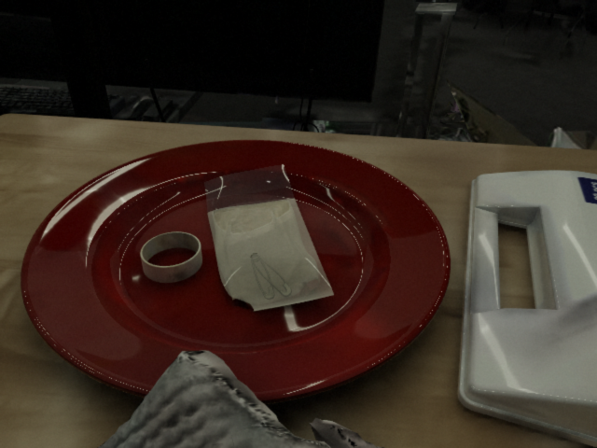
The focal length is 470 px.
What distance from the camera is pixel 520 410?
217 millimetres

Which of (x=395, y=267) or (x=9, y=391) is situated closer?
(x=9, y=391)

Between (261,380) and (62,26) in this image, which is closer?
(261,380)

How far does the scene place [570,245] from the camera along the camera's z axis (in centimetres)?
29.3

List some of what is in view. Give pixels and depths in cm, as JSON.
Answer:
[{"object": "white packet", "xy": [243, 229], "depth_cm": 31.9}]

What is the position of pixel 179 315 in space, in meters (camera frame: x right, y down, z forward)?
(-0.068, 0.052, 0.266)

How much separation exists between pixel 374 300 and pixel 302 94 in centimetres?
79.8

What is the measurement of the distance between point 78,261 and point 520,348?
0.250m

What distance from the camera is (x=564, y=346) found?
9.04 inches

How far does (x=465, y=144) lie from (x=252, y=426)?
0.402 meters

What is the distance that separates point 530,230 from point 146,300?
0.882 feet

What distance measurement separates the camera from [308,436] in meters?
0.213

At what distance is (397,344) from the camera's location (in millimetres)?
223

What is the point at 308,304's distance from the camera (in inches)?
10.85

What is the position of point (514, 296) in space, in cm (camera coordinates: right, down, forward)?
(13.6, 4.5, 29.3)

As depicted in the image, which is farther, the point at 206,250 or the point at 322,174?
the point at 322,174

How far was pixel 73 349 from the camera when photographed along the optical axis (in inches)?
8.48

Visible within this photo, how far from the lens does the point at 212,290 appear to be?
28.1 cm
